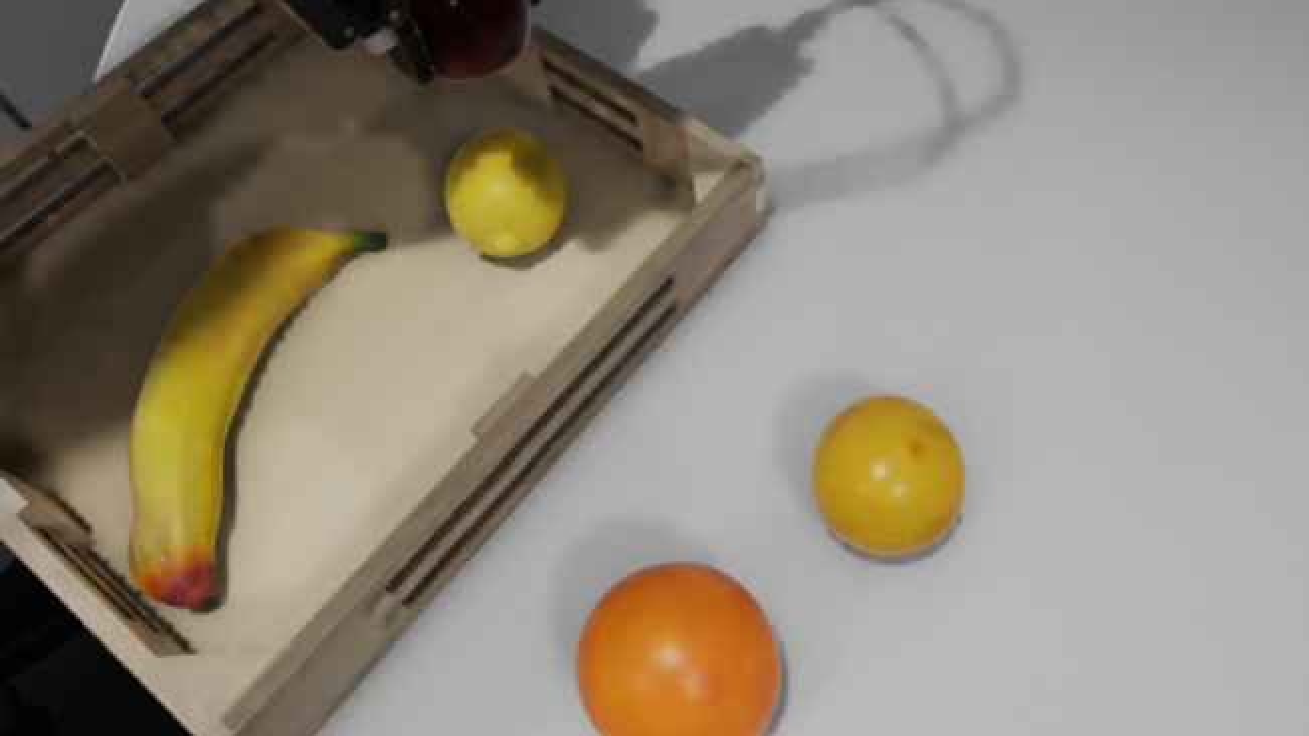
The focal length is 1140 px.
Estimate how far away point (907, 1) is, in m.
0.61
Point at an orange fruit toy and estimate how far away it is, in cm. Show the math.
Position in the image: (672, 650)
Edge pixels: (575, 668), (779, 668)
Apparent span = 779 - 575 = 204 px
True span ≈ 7.0 cm
Distance = focal length * true span / apparent span = 1140 * 7.0 / 204 = 39.1 cm
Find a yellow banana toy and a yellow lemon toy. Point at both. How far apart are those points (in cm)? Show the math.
Yellow banana toy: at (238, 306), depth ≈ 48.5 cm
Yellow lemon toy: at (505, 169), depth ≈ 49.5 cm
Gap in the image plane ≈ 12.6 cm
Depth gap = 49.5 - 48.5 = 1.0 cm
Total distance = sqrt(gap in the image plane^2 + depth gap^2) = sqrt(12.6^2 + 1.0^2) = 12.6 cm
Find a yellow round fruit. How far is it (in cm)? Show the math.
Position in the image: (893, 445)
Edge pixels: (887, 394), (887, 555)
Apparent span = 555 - 394 = 161 px
True span ≈ 6.0 cm
Distance = focal length * true span / apparent span = 1140 * 6.0 / 161 = 42.5 cm
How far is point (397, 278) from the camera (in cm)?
52.5
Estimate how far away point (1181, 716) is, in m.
0.42
